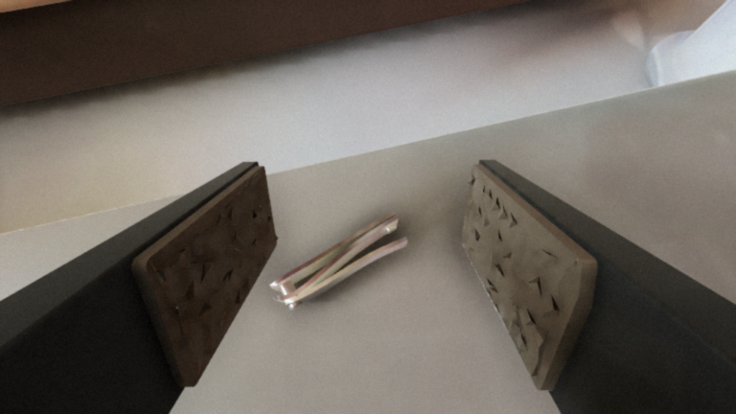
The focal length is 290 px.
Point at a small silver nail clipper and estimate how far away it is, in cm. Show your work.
Pixel: (368, 238)
Edges: (329, 248), (346, 277)
Size in pixels = sqrt((346 - 329)^2 + (277 - 248)^2) = 34 px
True size ≈ 1.1 cm
Depth = focal length * true size / size in pixels = 290 * 1.1 / 34 = 9.4 cm
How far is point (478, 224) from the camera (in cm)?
7.2
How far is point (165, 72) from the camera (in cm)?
66.9
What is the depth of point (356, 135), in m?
0.668
